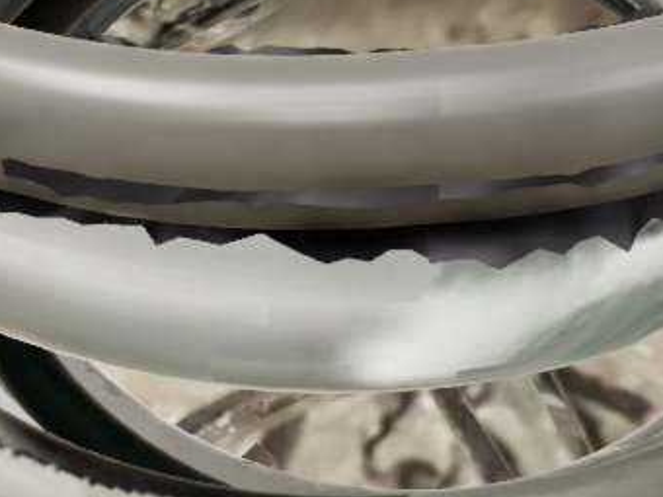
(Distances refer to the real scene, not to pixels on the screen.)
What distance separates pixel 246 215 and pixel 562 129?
3.8 cm

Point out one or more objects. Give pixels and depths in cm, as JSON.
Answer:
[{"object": "dark grey ring", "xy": [172, 123], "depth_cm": 11.5}]

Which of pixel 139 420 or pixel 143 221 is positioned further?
pixel 139 420

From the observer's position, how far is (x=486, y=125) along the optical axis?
4.57 inches

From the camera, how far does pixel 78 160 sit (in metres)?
0.12

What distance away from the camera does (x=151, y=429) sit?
10.35 inches

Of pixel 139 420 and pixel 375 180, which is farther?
pixel 139 420

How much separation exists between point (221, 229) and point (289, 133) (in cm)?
2.0

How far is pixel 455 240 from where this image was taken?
12.9 cm

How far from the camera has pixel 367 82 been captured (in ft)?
0.38

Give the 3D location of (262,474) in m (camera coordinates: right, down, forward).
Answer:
(-0.018, 0.057, 0.258)

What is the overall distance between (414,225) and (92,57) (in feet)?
0.15

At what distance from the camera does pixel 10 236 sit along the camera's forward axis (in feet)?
0.45

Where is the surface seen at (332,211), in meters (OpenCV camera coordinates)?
(0.000, -0.005, 0.124)

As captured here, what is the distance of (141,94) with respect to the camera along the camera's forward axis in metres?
0.12

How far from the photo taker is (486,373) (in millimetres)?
151

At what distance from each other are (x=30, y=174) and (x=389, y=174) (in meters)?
0.04
